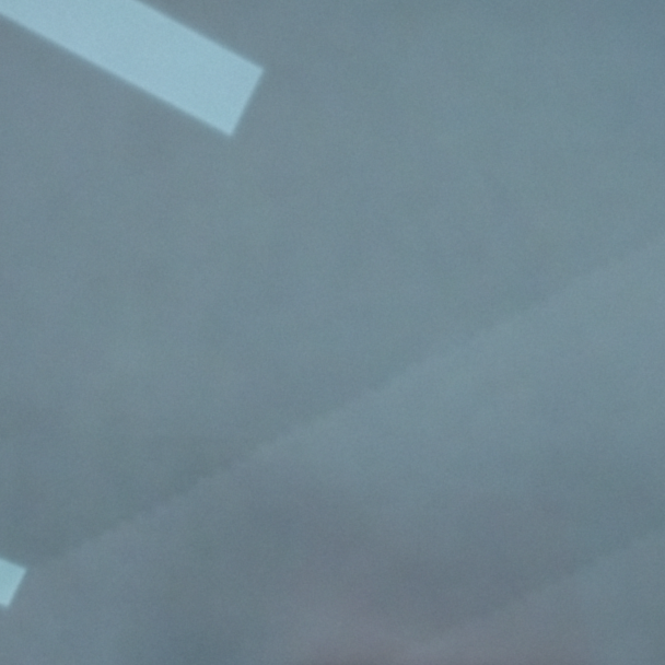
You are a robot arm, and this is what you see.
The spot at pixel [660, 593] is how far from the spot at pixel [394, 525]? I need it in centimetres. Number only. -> 4.0
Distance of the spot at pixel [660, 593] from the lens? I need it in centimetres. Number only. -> 15.9
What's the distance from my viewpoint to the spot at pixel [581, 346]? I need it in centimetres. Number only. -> 14.1
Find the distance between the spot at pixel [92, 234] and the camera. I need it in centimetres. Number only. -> 13.7
